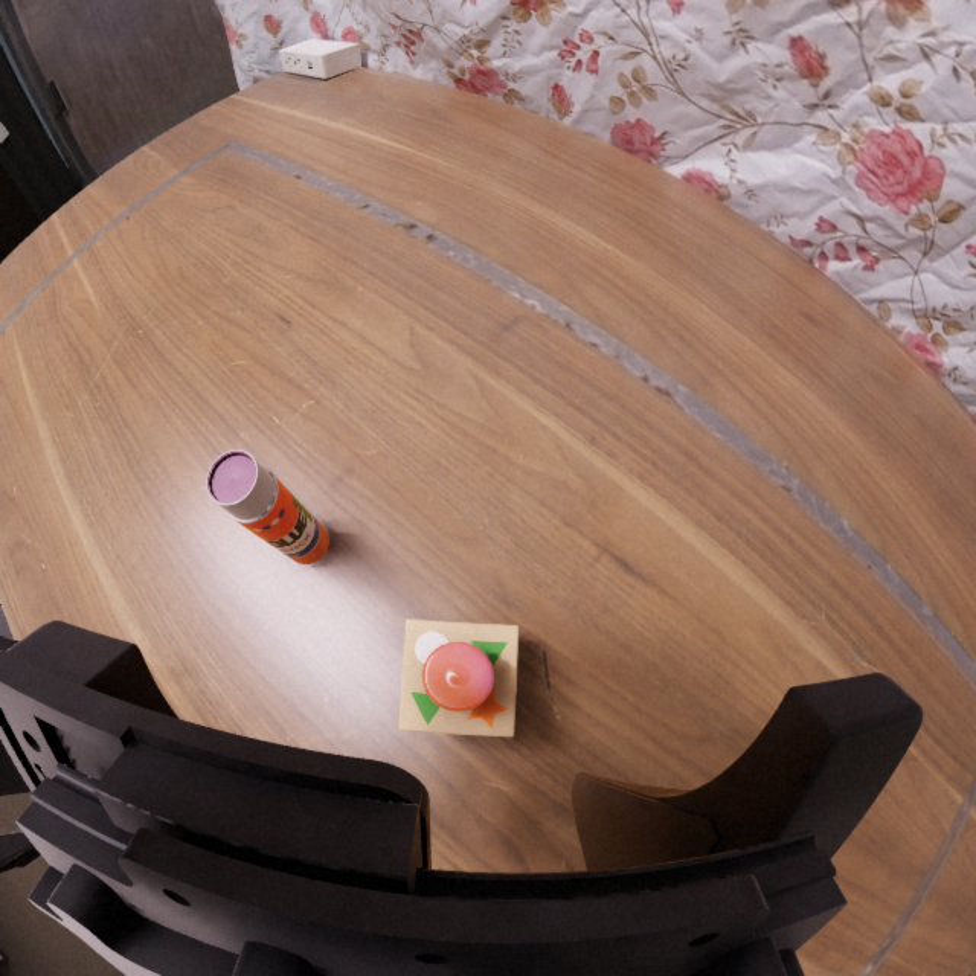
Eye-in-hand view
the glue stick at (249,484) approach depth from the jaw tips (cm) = 6
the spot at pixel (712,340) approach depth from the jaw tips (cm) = 23
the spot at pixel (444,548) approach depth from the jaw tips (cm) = 14
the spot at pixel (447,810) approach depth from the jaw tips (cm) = 5
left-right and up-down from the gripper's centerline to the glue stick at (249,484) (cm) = left 9; up 9
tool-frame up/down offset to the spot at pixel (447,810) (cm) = down 9
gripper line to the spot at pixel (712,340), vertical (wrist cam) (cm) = up 15
